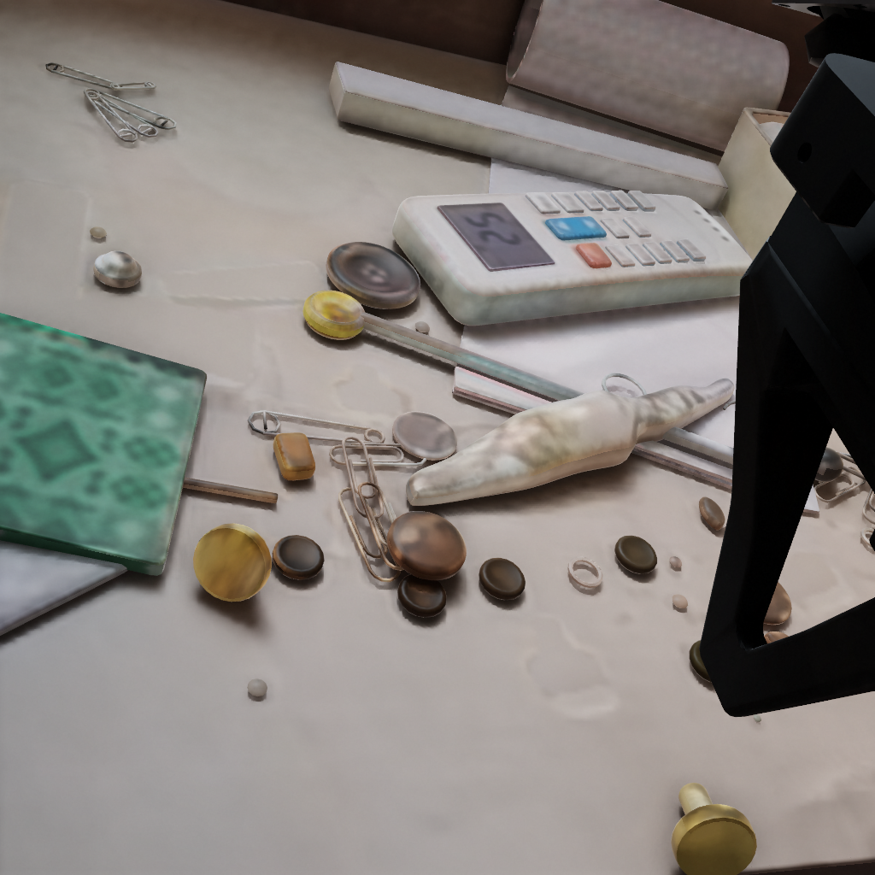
**Question:** how far away is the brass-colored knob at (729, 845) from the camera in this shot
**Answer:** about 21.1 centimeters

**Question:** What's the spatial distance between the white remote control at (488, 275) and the brass-colored knob at (729, 845)?
**Answer:** about 18.7 centimeters

**Question:** Tell me the width of the brown button at (434, 540) in the real world.
**Answer:** about 2.0 centimeters

